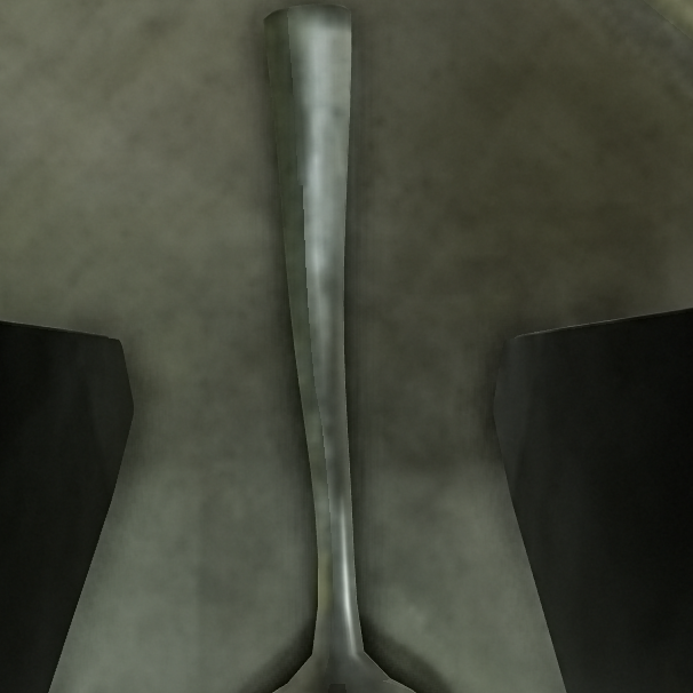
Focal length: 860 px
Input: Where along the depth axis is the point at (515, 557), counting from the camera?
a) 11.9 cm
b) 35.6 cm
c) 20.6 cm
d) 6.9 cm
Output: a
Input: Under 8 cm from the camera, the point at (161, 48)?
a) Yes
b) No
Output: b
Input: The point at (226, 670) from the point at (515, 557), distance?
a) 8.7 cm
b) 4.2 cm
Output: b
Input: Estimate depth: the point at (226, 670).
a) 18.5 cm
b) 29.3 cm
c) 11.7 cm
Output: c
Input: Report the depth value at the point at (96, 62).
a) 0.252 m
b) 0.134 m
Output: b
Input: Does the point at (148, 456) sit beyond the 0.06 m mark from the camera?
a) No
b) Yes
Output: b
